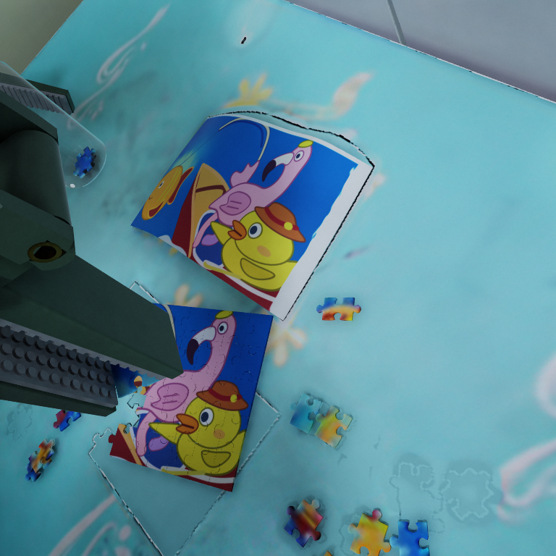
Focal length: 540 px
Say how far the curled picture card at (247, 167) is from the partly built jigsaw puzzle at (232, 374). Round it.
0.13m
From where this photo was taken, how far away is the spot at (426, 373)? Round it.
0.28m
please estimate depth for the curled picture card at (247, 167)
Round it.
0.36m
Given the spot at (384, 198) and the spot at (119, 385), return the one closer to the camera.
the spot at (119, 385)
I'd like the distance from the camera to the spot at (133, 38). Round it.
0.50m
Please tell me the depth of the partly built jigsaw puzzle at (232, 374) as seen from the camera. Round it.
0.32m
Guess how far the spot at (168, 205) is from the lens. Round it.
0.38m
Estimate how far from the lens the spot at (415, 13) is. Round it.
0.33m
